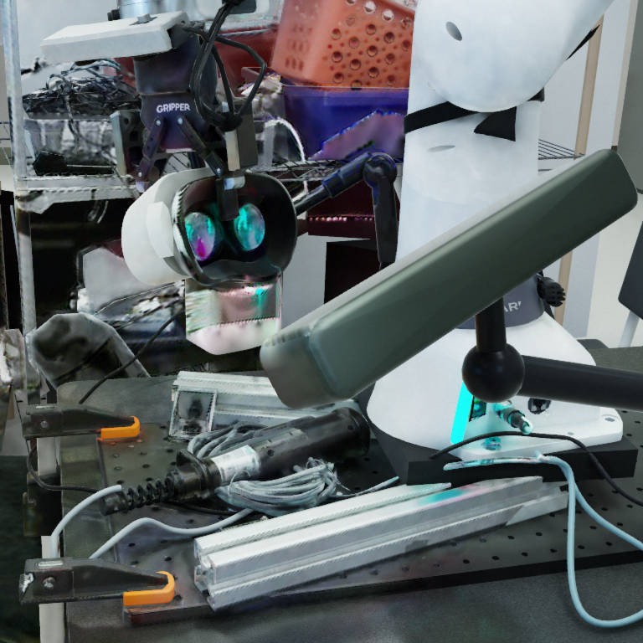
- Tell which is farther away: the grey cable at 247,493 or the spot at 440,311. Return JSON.
- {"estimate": "grey cable at 247,493"}
- I'd like the distance from the camera to the black cylinder at 325,439. In m, please. Return JSON.
- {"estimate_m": 0.915}
- Estimate the distance from the camera to the spot at 472,359. In m, please. Return JSON.
- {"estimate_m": 0.410}
- Please identify which of the spot at 260,562 and the white curved shell at 218,257 is nearest the camera. Return JSON.
- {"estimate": "spot at 260,562"}
- What depth does the camera see the spot at 590,618 at? In m, please. Return JSON.
- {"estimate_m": 0.749}
- With the spot at 398,301 as zero, what's the depth of the spot at 516,501? In m, please. Return JSON.
- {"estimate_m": 0.508}
